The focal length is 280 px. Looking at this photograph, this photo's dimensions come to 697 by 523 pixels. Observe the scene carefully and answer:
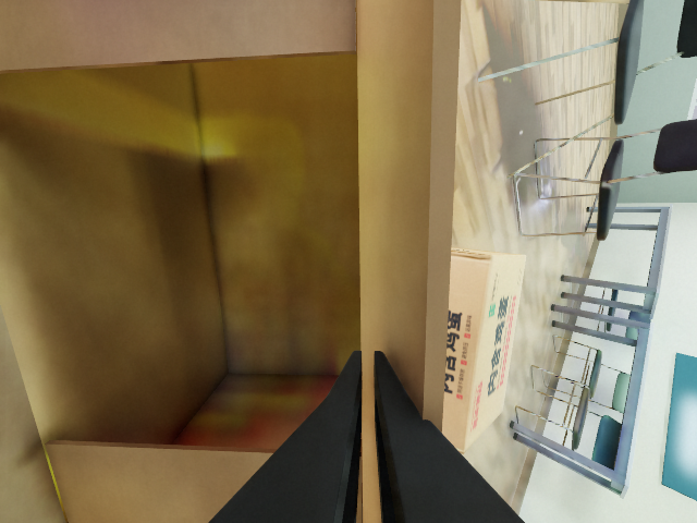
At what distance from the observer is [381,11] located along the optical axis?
8.8cm

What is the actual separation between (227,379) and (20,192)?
1.521ft

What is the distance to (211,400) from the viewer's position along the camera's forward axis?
0.530m

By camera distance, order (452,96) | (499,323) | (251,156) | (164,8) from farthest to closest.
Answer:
(499,323)
(251,156)
(164,8)
(452,96)

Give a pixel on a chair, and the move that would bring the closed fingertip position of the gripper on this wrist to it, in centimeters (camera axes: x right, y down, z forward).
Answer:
(672, 156), offset (143.5, -50.7, 114.5)

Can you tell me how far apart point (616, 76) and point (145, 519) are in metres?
1.790

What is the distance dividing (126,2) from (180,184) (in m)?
0.311

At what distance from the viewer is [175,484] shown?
0.866ft

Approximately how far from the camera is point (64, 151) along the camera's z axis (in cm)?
28.4

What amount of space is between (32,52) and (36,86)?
104mm

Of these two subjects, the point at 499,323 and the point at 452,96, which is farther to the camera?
the point at 499,323

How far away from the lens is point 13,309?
243mm

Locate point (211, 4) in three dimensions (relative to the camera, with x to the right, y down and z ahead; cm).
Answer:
(-8.6, -16.2, 17.8)

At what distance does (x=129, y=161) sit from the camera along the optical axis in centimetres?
36.1

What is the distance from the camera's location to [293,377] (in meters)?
0.594

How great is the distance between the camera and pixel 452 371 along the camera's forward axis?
856mm

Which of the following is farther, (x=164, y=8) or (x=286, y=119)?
(x=286, y=119)

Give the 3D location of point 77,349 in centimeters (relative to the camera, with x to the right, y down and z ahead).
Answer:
(-28.5, 9.2, 29.6)
